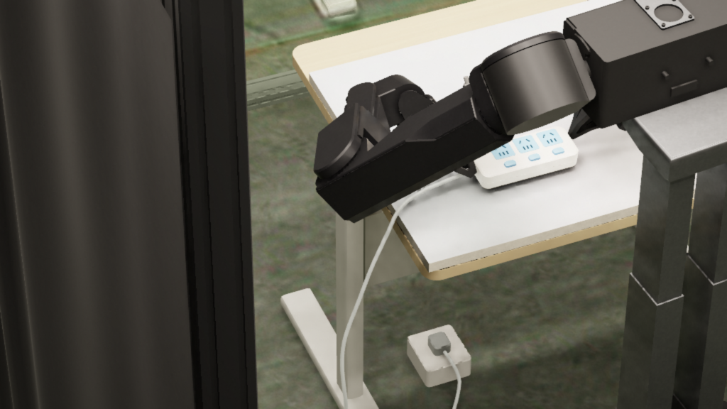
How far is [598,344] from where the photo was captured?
4.935m

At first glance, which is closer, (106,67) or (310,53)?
(106,67)

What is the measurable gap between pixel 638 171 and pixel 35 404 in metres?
1.181

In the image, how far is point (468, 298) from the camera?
5024 millimetres

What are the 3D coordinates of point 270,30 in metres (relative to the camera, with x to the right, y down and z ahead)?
(-0.198, -0.370, 5.631)

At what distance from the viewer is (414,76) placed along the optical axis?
4.386m

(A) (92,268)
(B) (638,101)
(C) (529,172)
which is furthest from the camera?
(C) (529,172)

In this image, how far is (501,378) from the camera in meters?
4.869

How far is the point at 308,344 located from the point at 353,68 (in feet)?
2.287

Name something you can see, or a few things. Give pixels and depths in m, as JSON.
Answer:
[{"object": "white power strip", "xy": [520, 152], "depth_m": 4.180}]

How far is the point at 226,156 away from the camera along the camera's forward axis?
2.434 m

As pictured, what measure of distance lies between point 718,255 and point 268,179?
1671mm

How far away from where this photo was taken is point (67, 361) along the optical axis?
10.284 ft

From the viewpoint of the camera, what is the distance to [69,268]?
2.968m

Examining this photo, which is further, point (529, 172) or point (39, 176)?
point (529, 172)

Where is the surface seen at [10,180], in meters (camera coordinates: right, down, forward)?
(-0.428, -0.029, 3.218)

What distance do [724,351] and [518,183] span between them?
47.3cm

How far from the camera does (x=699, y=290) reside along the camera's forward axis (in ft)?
12.597
